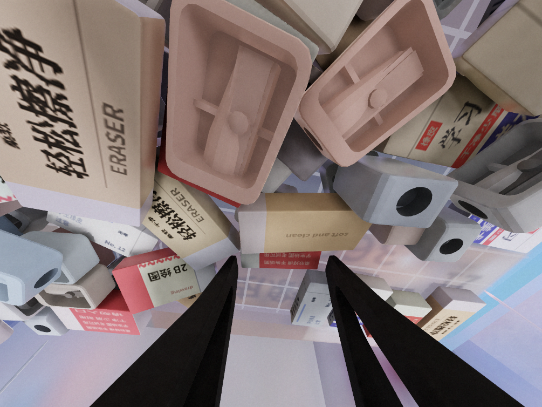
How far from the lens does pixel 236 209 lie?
0.07 m

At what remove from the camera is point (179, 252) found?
0.237 feet

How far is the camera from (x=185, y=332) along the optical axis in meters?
0.05

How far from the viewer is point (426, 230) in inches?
2.74

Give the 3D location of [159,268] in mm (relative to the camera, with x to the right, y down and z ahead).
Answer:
(-57, 33, 81)

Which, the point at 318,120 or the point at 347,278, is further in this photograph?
the point at 347,278

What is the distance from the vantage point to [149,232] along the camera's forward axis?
8.5 centimetres

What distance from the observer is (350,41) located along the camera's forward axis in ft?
0.16

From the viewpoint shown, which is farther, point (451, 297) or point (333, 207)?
point (451, 297)

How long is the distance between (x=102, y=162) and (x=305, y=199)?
5.6 cm

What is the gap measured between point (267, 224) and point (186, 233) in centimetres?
3.6

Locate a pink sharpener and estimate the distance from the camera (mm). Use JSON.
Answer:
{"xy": [374, 95], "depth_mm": 36}

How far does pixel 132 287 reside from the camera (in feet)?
0.26

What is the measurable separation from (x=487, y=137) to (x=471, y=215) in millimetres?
46

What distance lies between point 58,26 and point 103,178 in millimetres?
27

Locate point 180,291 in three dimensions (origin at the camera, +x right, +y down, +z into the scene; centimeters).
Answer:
(-4.9, 4.8, 8.8)

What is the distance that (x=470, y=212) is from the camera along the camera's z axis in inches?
2.28

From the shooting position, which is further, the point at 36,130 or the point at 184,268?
the point at 184,268
